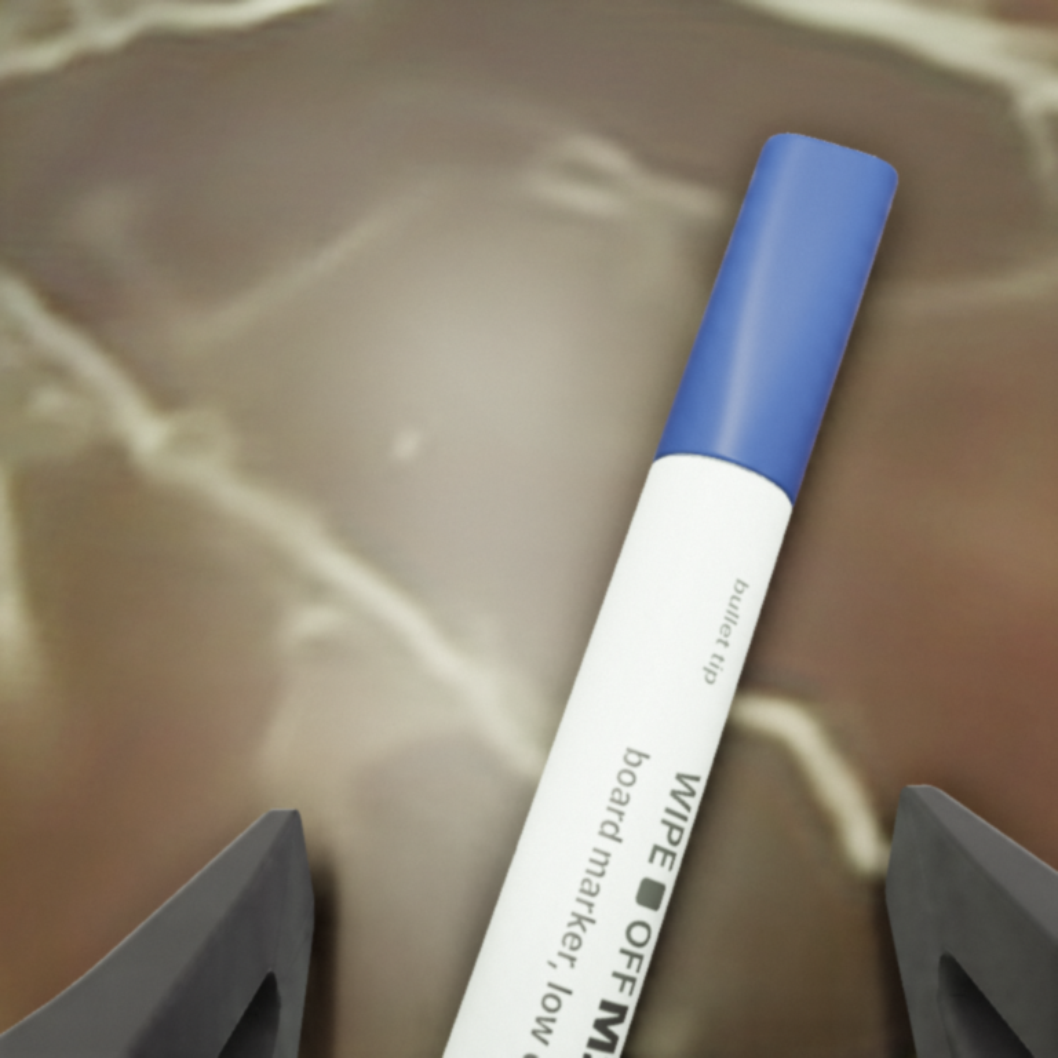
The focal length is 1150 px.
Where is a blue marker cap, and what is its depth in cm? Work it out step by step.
Location: (830, 214)
Edge pixels: (711, 292), (848, 336)
Apparent span = sqrt((848 - 711)**2 + (336 - 292)**2) = 144 px
Real span ~ 1.5 cm
Distance = focal length * real span / apparent span = 1150 * 1.5 / 144 = 12.0 cm
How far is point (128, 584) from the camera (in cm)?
13.1
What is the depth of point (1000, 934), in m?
0.08
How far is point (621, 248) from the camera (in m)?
0.14
